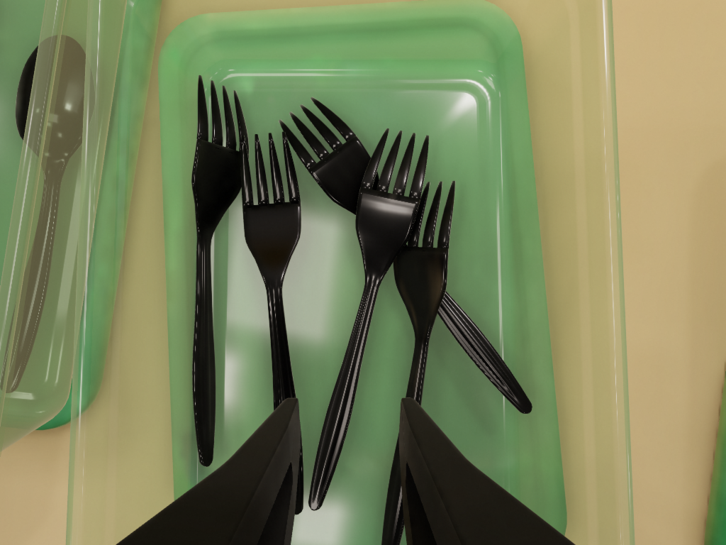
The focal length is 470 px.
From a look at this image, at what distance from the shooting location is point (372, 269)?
0.185 metres

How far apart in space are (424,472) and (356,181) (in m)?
0.125

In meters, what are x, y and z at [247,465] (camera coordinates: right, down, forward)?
(-0.019, 0.032, 0.077)

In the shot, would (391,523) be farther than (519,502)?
Yes

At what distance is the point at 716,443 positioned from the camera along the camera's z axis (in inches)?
7.57

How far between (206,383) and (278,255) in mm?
56

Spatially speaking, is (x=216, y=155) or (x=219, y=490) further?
(x=216, y=155)

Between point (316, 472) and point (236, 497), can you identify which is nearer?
point (236, 497)

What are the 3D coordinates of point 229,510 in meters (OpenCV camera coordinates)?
(-0.018, 0.032, 0.064)

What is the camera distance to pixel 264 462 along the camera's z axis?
7.8 centimetres

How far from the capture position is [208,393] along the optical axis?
0.590 feet

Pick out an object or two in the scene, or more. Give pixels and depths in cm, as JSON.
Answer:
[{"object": "black fork", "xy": [383, 214], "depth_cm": 17.9}]

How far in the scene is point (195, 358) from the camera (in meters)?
0.178

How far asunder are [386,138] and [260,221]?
0.195ft

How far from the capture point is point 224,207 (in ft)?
0.617

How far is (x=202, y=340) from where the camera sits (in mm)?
180

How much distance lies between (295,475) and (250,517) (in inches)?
1.58

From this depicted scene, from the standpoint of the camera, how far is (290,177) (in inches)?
7.42
